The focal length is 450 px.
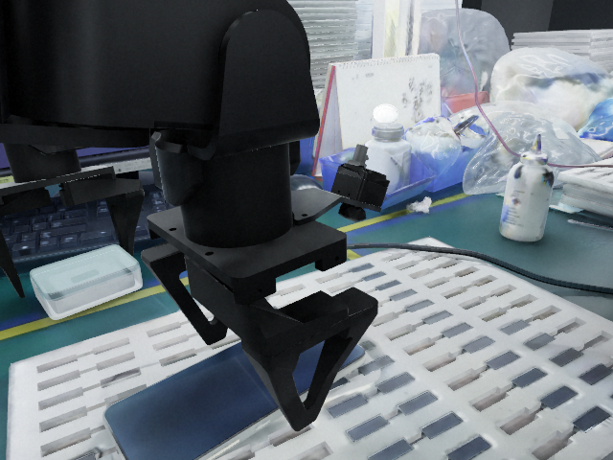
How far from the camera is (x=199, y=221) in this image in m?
0.212

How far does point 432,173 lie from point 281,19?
52.6 cm

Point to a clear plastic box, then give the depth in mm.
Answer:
(67,290), 399 mm

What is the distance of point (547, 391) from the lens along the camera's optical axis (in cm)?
28.7

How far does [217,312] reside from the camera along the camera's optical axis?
20.8 centimetres

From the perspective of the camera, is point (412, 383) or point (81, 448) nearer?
point (81, 448)

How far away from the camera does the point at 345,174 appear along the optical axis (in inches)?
11.19

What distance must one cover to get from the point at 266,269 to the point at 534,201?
1.370 ft

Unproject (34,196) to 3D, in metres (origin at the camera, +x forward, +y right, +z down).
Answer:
(0.423, -0.257, -0.031)

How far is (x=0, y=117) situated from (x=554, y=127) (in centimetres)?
83.5

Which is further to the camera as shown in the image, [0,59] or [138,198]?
[138,198]

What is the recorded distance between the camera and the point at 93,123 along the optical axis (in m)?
0.154

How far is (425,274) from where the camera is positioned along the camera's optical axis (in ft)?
1.419

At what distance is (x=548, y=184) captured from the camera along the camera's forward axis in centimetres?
50.3

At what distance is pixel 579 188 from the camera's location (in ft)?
1.923

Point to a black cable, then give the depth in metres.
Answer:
[449, 249], 0.449 metres

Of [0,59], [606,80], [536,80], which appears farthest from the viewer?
[606,80]

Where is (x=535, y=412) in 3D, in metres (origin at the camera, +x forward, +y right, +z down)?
(0.277, 0.137, 0.109)

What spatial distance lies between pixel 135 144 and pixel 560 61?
1.141 m
